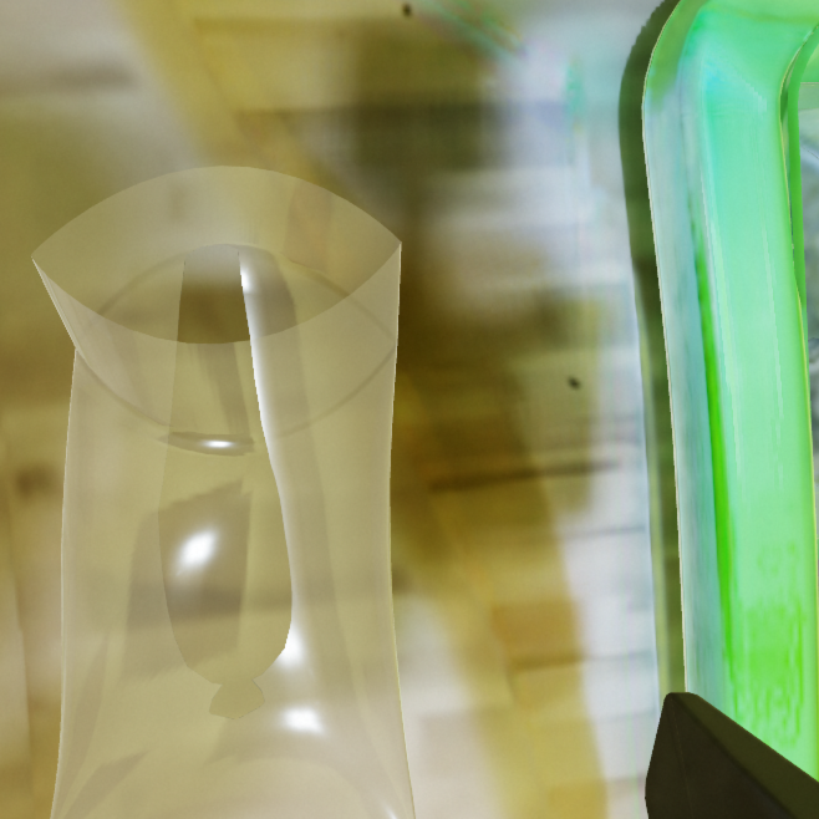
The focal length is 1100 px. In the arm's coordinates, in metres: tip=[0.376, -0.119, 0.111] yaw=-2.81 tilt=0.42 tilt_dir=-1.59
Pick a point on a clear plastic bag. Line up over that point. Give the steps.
Clear plastic bag: pixel (188, 672)
Spot straight below the gripper: (188, 476)
Error right in the picture ~ 0.003 m
Error up in the picture ~ -0.051 m
Picture right, in the arm's axes = (cos(yaw), sin(yaw)) = (cos(-2.81), sin(-2.81)) = (-0.946, -0.326)
Picture up, in the arm's axes = (-sin(yaw), cos(yaw)) = (0.326, -0.946)
Move = error right * picture right + error up * picture up = 0.003 * (-0.946, -0.326) + (-0.051) * (0.326, -0.946) = (-0.019, 0.047) m
Target = tip + move = (0.376, -0.119) + (-0.019, 0.047) = (0.357, -0.072) m
Length of the move = sqrt((-0.019)**2 + 0.047**2) = 0.051 m
Lined up to begin with (within 0.02 m)? 0.051 >= 0.02, so no
